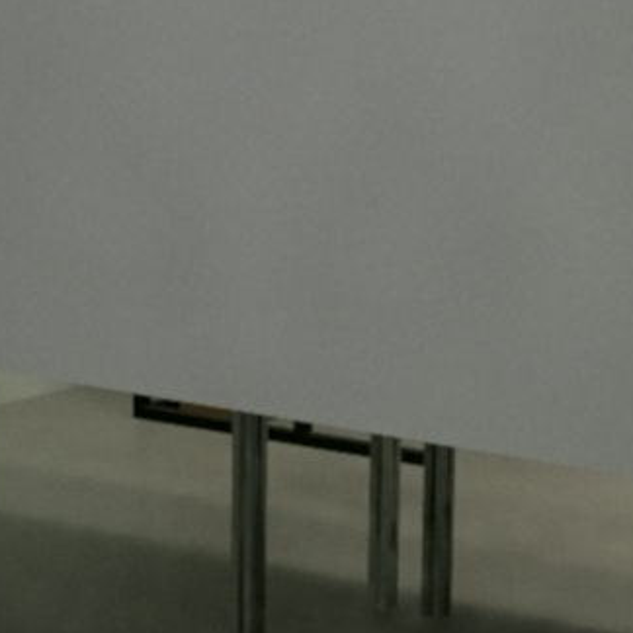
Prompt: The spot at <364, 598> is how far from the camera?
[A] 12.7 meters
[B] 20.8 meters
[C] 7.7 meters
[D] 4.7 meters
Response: D

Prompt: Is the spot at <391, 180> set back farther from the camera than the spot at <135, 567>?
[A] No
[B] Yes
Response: A

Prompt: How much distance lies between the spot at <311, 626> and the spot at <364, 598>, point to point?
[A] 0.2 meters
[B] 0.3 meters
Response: A

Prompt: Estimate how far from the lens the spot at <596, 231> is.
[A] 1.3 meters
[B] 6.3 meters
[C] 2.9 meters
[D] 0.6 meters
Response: C

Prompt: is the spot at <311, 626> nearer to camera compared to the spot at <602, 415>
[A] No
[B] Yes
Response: A

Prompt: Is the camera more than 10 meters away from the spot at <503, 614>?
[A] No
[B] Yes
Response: A

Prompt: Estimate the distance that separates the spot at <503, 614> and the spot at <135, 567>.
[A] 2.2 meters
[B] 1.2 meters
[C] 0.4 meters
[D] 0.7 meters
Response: D

